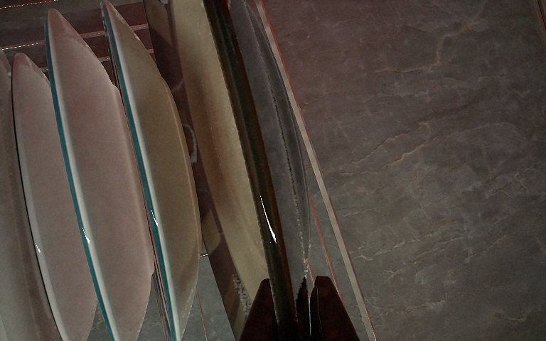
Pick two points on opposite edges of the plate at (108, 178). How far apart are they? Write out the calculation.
Physical size ≈ 15.5 cm
Edges: (70, 25), (137, 338)
Apparent size = √((137 - 70)² + (338 - 25)²) = 320 px
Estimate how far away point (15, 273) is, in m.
0.14
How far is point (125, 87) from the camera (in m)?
0.14
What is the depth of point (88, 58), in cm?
17.5
